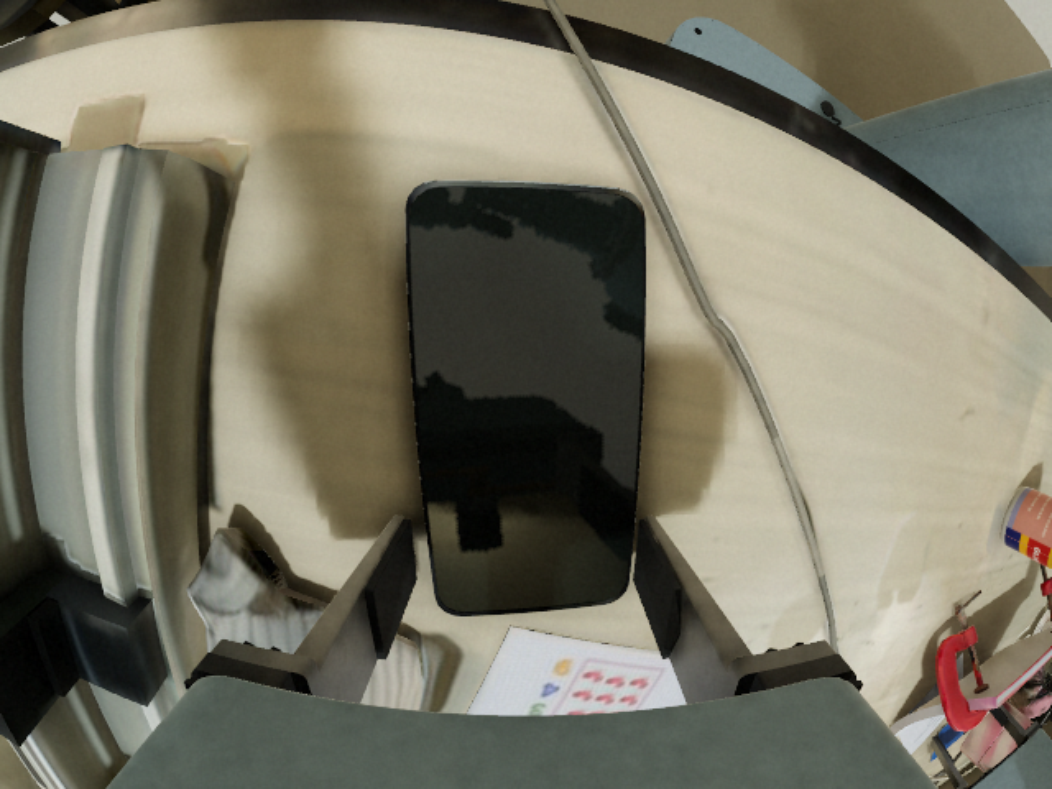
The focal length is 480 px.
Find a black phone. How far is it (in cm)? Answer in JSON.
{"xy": [508, 280], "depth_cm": 16.1}
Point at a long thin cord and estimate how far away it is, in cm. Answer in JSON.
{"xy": [678, 239], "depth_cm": 17.0}
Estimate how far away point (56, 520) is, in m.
0.109
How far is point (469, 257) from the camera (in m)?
0.157
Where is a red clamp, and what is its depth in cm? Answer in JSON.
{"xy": [949, 696], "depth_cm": 22.1}
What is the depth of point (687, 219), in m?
0.174
